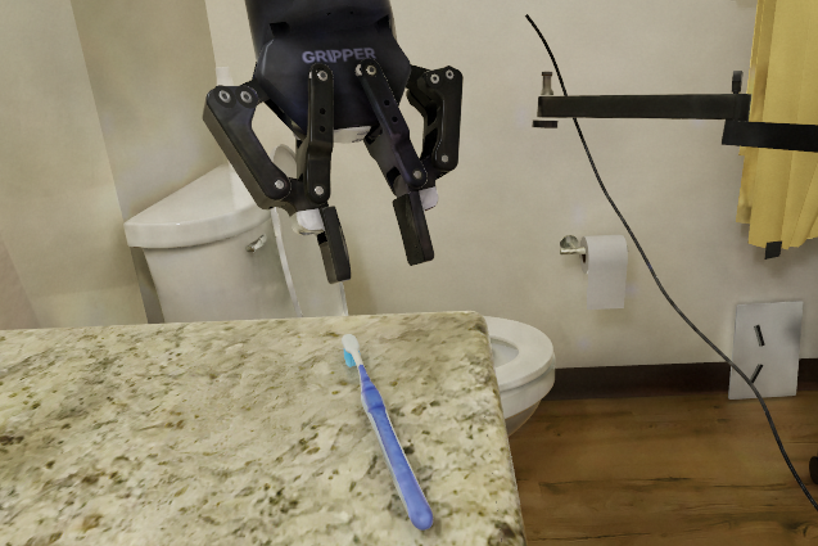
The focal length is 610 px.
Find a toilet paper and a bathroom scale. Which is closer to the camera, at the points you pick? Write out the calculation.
Toilet paper: pixel (604, 252), depth ~ 154.5 cm
Bathroom scale: pixel (769, 370), depth ~ 174.0 cm
Depths: 154.5 < 174.0
Answer: toilet paper
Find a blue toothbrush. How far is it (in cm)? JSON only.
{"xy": [384, 437], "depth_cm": 32.9}
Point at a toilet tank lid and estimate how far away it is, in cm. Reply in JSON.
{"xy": [180, 216], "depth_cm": 97.2}
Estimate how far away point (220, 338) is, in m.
0.471
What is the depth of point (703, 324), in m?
1.728
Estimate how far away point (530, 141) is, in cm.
155.5
